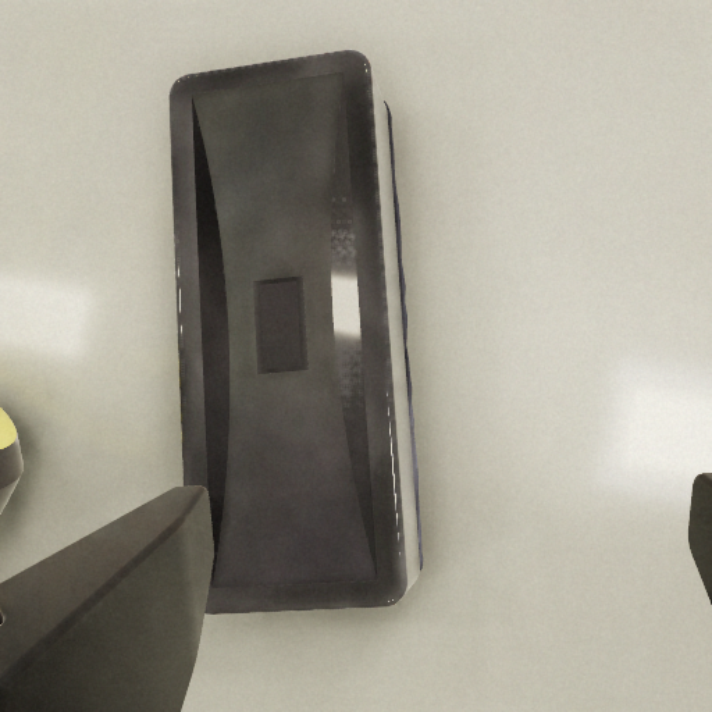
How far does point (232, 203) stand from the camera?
0.629 feet

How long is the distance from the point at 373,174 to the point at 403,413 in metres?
0.05

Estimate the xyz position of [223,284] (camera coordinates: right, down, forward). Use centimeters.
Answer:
(-3.0, -1.6, 19.0)

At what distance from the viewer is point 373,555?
0.580ft

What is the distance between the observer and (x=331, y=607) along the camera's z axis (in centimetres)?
17.7

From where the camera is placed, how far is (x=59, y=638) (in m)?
0.07

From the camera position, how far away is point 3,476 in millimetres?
194

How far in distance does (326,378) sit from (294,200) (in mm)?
41

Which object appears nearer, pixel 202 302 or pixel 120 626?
pixel 120 626

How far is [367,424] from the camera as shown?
0.590 ft

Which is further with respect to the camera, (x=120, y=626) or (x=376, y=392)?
(x=376, y=392)

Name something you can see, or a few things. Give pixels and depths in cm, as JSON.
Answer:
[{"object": "black duster", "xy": [271, 212], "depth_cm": 19.0}]

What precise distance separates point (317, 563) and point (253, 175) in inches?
3.41

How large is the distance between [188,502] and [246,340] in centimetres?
9.2

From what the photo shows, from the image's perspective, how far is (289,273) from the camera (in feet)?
0.62

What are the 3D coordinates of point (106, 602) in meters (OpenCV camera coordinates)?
(-0.022, 0.022, 0.074)

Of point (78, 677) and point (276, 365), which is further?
point (276, 365)

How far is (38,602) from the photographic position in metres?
0.07
